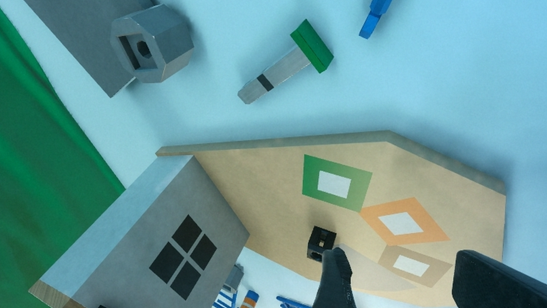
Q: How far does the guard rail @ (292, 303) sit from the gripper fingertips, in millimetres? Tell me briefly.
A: Looks like 380 millimetres.
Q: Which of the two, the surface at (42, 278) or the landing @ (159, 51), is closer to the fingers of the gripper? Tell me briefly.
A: The nearer one: the landing @ (159, 51).
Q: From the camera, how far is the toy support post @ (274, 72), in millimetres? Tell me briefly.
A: It's 164 millimetres away.
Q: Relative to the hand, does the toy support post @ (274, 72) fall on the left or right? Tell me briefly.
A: Left, as far as I can tell.
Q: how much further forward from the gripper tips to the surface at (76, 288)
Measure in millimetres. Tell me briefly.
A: 47 millimetres more.
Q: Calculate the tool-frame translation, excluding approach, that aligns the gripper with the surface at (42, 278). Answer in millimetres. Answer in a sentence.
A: It's 218 millimetres left and 64 millimetres down in the gripper's frame.
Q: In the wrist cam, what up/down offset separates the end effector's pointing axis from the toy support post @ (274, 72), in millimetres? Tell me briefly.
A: Shift 77 millimetres up to line up.
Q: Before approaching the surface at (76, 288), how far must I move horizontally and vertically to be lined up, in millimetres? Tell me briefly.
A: Jog 176 millimetres left and 54 millimetres down.
